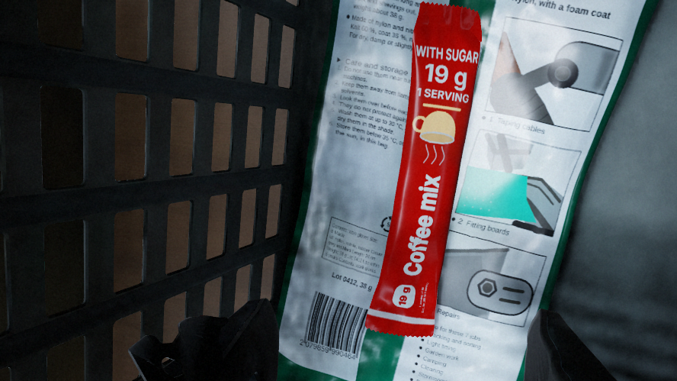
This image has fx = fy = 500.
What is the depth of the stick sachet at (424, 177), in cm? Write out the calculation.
Real size ~ 15.6 cm
Edges: (399, 335), (453, 5)
Size in the image = sqrt((453 - 399)**2 + (335 - 5)**2) = 334 px
Distance = focal length * real size / size in the image = 500 * 15.6 / 334 = 23.4 cm
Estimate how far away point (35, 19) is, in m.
0.118
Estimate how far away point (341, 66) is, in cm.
23.8
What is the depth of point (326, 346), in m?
0.263
